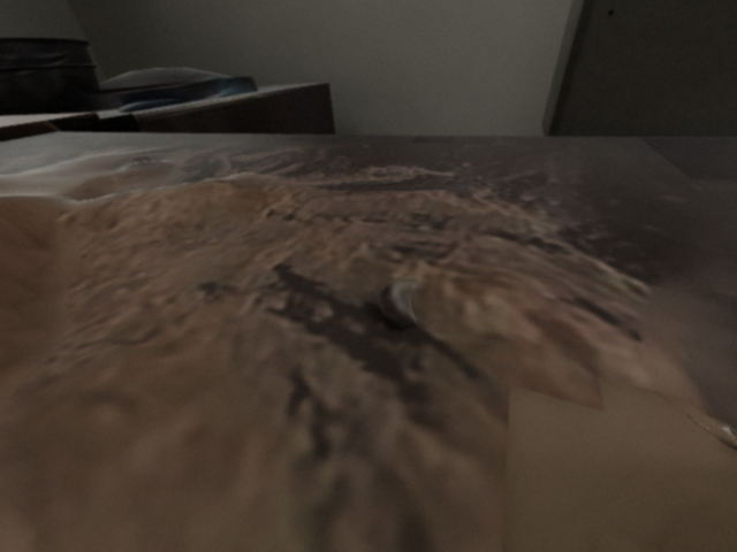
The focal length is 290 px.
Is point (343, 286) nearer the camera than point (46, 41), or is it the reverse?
Point (343, 286).

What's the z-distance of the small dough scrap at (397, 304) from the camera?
78 mm.

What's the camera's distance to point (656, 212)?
118 mm.

